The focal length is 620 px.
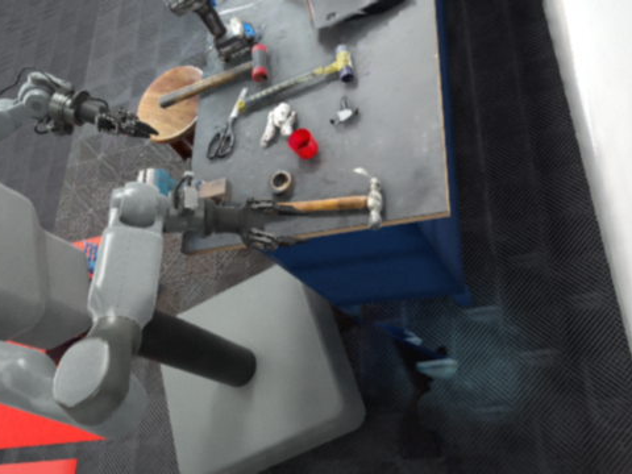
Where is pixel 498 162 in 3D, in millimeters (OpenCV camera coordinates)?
(642, -262, 2164)

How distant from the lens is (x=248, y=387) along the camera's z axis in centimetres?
196.7

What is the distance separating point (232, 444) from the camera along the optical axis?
1.92 meters

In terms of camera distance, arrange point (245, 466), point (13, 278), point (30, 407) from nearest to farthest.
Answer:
point (30, 407)
point (13, 278)
point (245, 466)

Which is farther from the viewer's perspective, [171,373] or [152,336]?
[171,373]

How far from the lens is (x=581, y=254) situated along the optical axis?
192.3 cm

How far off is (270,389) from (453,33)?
1547 millimetres

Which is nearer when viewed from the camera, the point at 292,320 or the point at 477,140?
the point at 292,320

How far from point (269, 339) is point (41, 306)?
93.0 centimetres

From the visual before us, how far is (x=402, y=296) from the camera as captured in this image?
1.96 m

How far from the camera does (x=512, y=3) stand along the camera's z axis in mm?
2387

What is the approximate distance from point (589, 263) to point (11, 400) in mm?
1633

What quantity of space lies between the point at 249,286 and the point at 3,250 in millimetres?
1039

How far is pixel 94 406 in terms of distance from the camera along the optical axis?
2.671ft

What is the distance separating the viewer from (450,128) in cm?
210.8

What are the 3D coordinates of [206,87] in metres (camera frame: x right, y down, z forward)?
(-0.277, -0.377, 1.581)

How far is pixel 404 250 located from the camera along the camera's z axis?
161.1 centimetres
